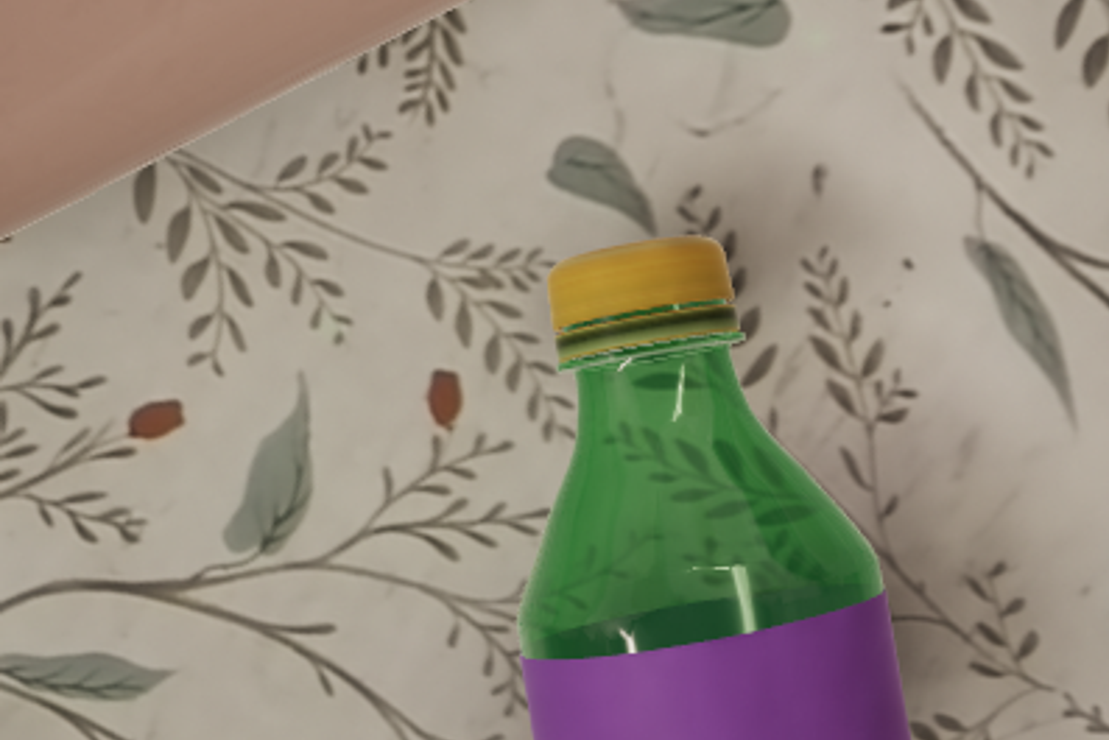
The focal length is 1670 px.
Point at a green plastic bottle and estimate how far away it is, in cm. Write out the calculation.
Location: (688, 601)
Edges: (516, 633), (882, 582)
Apparent span = sqrt((882 - 516)^2 + (633 - 582)^2) = 370 px
Real span ≈ 5.8 cm
Depth = focal length * real span / apparent span = 1670 * 5.8 / 370 = 26.2 cm
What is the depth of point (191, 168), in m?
0.296
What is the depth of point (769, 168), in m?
0.307
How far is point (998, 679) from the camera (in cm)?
30.9
